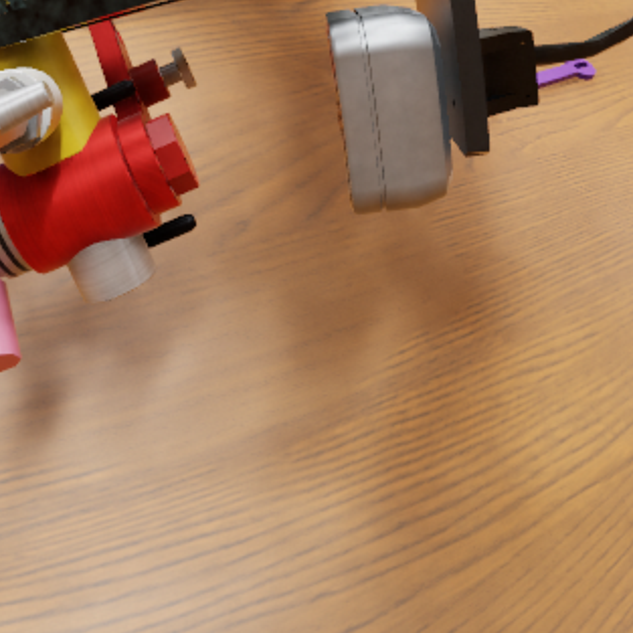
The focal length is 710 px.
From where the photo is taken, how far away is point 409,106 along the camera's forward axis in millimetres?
136

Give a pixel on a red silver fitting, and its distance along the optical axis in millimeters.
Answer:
(142,140), 163 millimeters

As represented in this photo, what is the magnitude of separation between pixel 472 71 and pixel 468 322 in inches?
6.87

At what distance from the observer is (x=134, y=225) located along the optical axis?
0.169m

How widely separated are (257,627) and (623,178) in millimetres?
316

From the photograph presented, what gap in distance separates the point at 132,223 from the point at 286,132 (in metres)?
0.193

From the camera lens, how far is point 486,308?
30.4cm

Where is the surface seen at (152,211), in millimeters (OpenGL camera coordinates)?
(-41, 26, -173)

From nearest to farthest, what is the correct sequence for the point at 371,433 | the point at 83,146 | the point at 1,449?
the point at 83,146 < the point at 1,449 < the point at 371,433

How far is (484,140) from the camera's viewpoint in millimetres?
140

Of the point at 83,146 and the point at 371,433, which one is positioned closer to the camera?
the point at 83,146

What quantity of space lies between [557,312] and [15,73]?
0.829 ft

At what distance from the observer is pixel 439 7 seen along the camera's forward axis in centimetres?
13.9

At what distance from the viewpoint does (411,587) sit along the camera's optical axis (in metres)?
0.225

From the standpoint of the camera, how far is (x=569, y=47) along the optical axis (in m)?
0.192

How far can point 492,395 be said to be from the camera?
0.278 m

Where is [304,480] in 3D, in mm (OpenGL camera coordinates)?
(-3, -56, -239)
